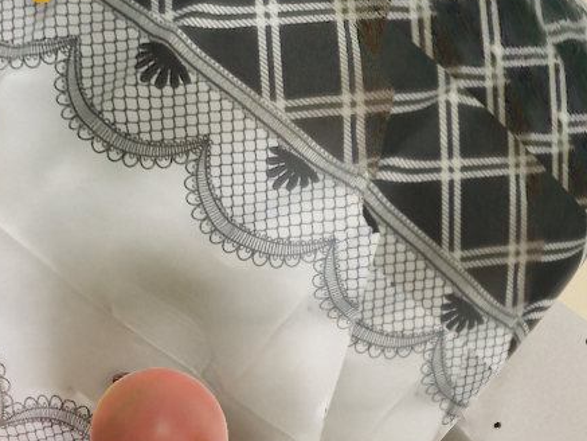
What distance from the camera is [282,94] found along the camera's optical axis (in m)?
0.425

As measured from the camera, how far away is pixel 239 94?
421 mm

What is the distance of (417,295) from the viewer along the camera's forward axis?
1.494 feet

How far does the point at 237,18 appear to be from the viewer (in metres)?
0.415

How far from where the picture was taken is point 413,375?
46.2cm

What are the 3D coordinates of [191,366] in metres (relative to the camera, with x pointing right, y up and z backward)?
(-0.066, -0.095, -0.436)

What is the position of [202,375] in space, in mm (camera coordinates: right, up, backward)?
(-59, -102, -438)

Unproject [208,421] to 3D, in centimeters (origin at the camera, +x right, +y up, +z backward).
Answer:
(-2.1, -5.2, -17.0)

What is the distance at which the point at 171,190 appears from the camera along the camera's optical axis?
421 mm

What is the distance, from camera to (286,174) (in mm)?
431

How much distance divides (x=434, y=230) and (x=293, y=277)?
100 millimetres

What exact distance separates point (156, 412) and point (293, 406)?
0.986 ft

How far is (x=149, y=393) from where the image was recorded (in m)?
0.167

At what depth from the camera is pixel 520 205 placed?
460 mm
